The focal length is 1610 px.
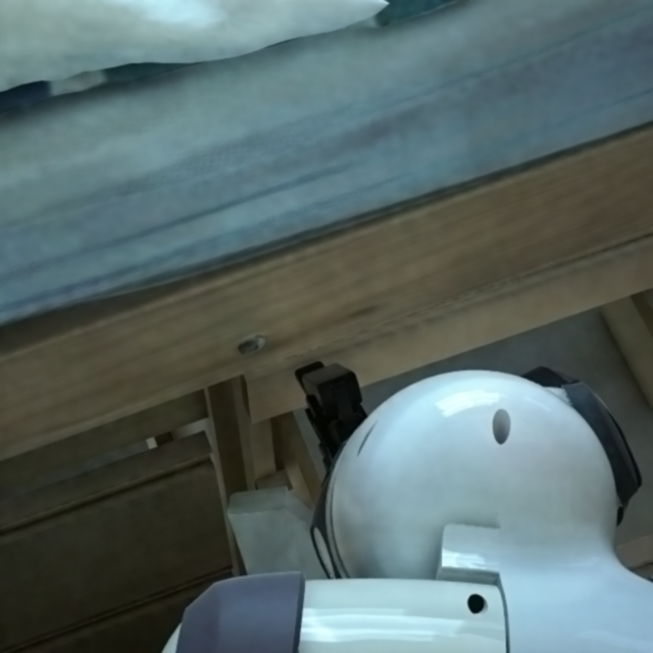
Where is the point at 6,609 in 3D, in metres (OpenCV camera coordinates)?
(-0.277, 0.245, 1.396)

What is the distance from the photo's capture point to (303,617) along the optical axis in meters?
0.502

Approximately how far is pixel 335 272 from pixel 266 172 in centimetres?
10.9

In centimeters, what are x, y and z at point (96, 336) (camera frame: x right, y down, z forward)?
(-12.3, 0.5, 86.5)

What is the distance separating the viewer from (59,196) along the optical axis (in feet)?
2.502

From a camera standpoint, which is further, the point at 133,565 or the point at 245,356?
the point at 133,565

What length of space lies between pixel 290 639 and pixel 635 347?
3.103 feet

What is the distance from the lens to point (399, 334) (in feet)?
4.049

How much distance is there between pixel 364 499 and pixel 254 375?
639mm

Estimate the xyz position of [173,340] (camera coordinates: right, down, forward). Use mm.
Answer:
(-85, 8, 898)

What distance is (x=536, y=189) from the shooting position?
0.916 m

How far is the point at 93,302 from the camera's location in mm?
863

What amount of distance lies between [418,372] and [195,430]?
211mm

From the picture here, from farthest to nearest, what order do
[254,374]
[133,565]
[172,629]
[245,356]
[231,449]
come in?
[172,629] > [133,565] > [231,449] > [254,374] > [245,356]

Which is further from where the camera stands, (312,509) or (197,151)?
(312,509)

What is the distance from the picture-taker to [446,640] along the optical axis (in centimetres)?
49.4

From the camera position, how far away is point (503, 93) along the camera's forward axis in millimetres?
839

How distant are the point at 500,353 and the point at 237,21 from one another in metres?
0.770

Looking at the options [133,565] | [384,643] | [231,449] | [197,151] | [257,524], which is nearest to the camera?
[384,643]

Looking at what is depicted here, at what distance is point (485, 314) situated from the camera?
1259 millimetres

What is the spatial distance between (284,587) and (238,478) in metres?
0.834

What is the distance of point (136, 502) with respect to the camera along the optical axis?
4.302 ft

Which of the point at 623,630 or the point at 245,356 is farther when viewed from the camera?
the point at 245,356
